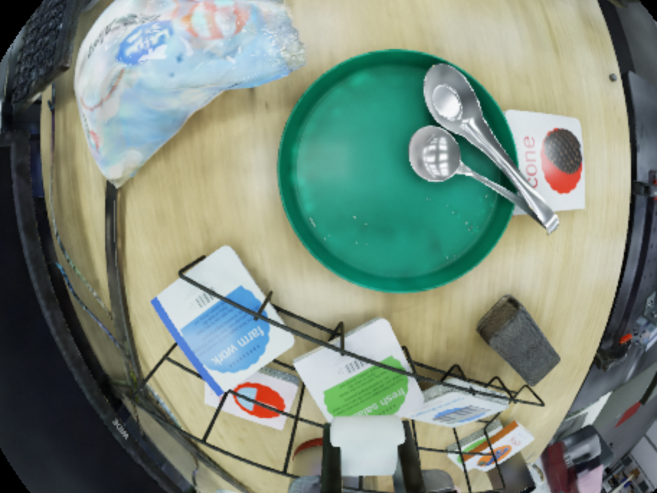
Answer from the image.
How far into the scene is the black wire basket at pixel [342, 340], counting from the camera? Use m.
0.198 m

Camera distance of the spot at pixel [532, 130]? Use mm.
166 mm

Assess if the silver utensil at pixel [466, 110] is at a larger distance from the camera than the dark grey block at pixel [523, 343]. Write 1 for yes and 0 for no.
0

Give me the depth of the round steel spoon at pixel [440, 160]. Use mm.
188 mm

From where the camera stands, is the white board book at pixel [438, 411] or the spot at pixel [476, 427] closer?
the white board book at pixel [438, 411]

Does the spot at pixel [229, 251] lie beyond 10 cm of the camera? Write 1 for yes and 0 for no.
1

